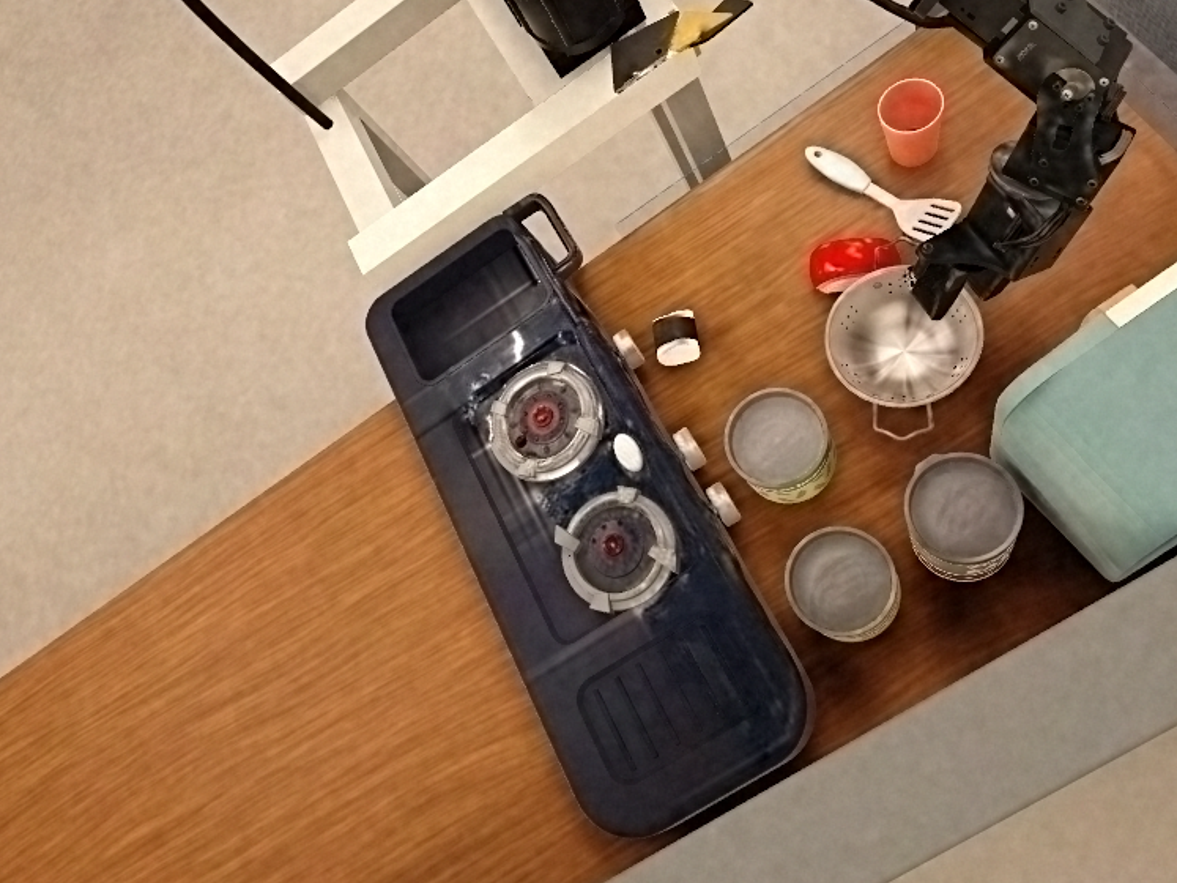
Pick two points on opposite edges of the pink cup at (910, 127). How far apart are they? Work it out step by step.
Actual size ≈ 6.0 cm
Edge pixels: (910, 78), (910, 166)
Size in pixels = 166 − 78 = 88 px
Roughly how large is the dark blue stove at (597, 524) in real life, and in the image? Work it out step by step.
Actual size ≈ 44.4 cm
Edge pixels: (467, 234), (721, 799)
Size in pixels = √((721 − 467)² + (799 − 234)²) = 619 px
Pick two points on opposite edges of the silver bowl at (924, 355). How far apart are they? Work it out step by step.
Actual size ≈ 9.6 cm
Edge pixels: (840, 294), (960, 384)
Size in pixels = √((960 − 840)² + (384 − 294)²) = 150 px
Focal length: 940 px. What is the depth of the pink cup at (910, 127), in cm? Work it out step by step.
Depth = focal length × actual size / size in pixels = 940 × 6.0 / 88 = 64.1 cm
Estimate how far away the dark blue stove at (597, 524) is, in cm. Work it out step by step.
Depth = focal length × actual size / size in pixels = 940 × 44.4 / 619 = 67.4 cm
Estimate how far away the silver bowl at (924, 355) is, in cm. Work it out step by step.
Depth = focal length × actual size / size in pixels = 940 × 9.6 / 150 = 60.2 cm
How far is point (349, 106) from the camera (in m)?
0.957
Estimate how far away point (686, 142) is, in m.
1.024
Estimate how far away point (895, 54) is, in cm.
70.3
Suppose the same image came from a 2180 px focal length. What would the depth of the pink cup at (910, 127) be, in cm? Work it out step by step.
Depth = focal length × actual size / size in pixels = 2180 × 6.0 / 88 = 148.6 cm
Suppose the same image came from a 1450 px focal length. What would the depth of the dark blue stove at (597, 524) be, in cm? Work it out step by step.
Depth = focal length × actual size / size in pixels = 1450 × 44.4 / 619 = 104.0 cm
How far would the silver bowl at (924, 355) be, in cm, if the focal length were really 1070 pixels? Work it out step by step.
Depth = focal length × actual size / size in pixels = 1070 × 9.6 / 150 = 68.5 cm
